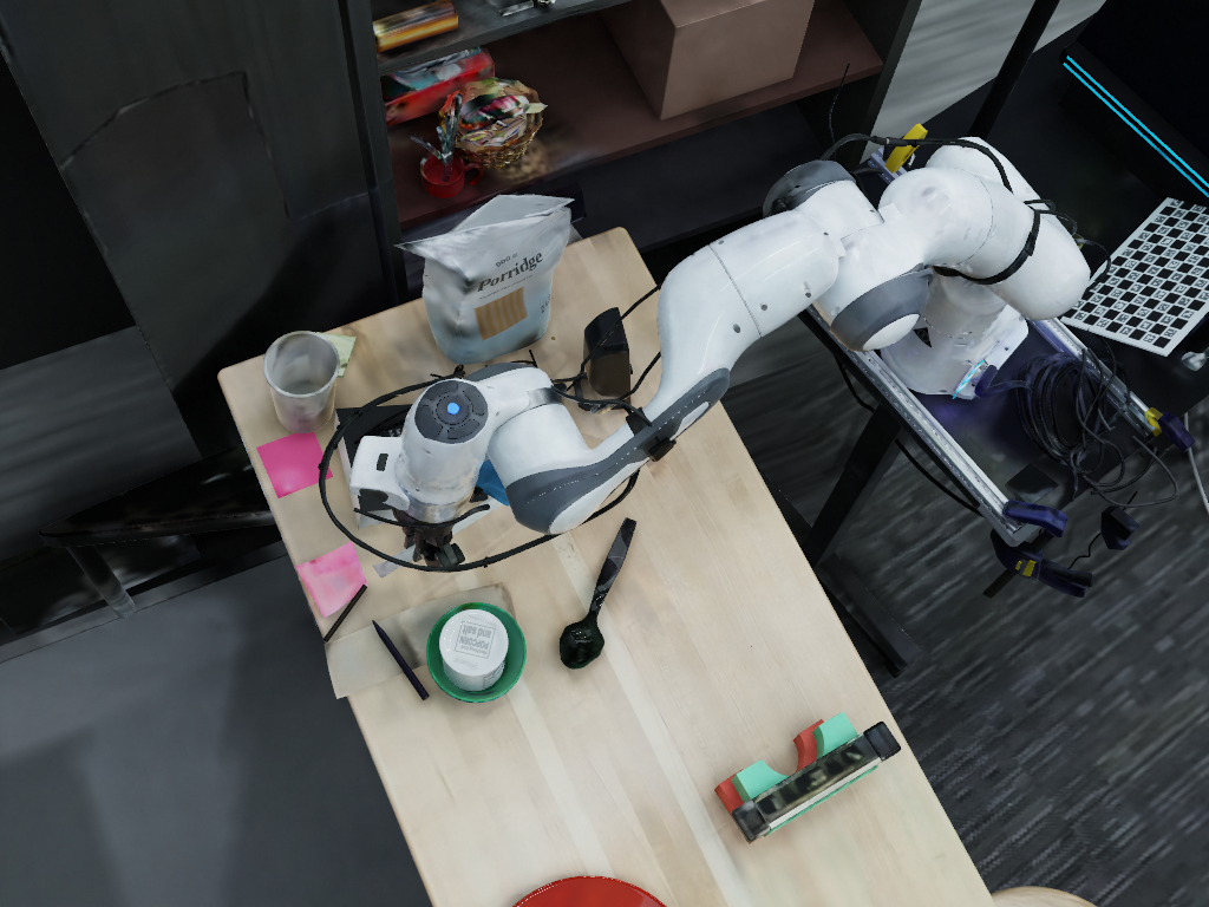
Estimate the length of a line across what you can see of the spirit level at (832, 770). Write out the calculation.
Physical size ≈ 21.4 cm
Endpoints: (737, 828), (892, 734)
Apparent size = √((892 - 737)² + (828 - 734)²) = 181 px
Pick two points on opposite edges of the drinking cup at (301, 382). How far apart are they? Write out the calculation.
Physical size ≈ 8.2 cm
Endpoints: (268, 382), (336, 382)
Apparent size = 336 - 268 = 68 px
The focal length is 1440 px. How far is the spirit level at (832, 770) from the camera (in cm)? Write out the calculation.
Distance from the camera = focal length · physical size / apparent size = 1440 · 21.4 / 181 = 170.3 cm
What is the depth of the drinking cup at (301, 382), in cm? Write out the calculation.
Distance from the camera = focal length · physical size / apparent size = 1440 · 8.2 / 68 = 173.6 cm
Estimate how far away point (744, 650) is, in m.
1.790
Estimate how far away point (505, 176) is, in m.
2.310
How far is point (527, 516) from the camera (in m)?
1.445
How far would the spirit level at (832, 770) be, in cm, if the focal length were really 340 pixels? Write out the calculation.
Distance from the camera = focal length · physical size / apparent size = 340 · 21.4 / 181 = 40.2 cm
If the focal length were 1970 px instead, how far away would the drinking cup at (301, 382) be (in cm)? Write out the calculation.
Distance from the camera = focal length · physical size / apparent size = 1970 · 8.2 / 68 = 237.6 cm
